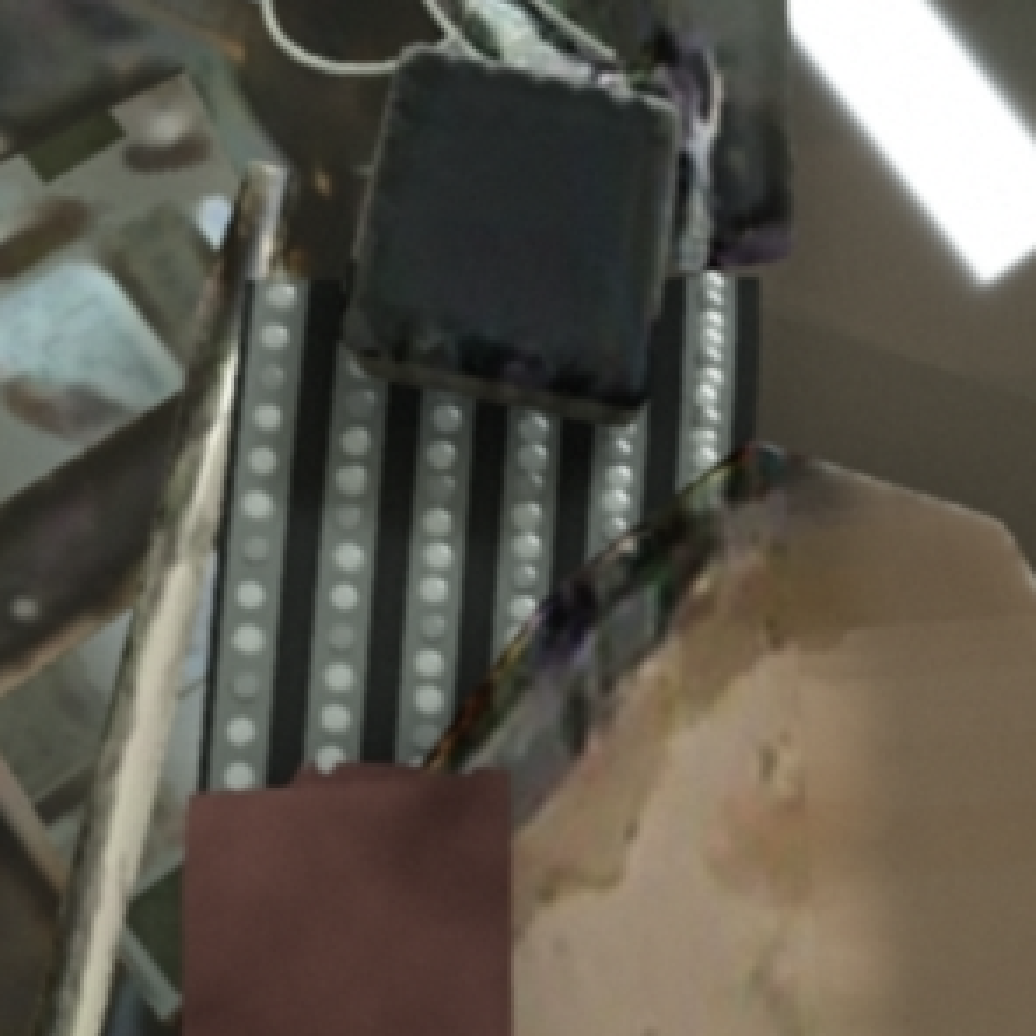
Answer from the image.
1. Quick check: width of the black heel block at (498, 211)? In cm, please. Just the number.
2.9
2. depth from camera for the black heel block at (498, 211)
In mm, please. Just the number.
132
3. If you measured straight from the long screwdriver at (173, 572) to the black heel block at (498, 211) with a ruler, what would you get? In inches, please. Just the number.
1.8
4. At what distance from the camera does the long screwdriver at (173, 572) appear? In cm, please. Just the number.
14.0
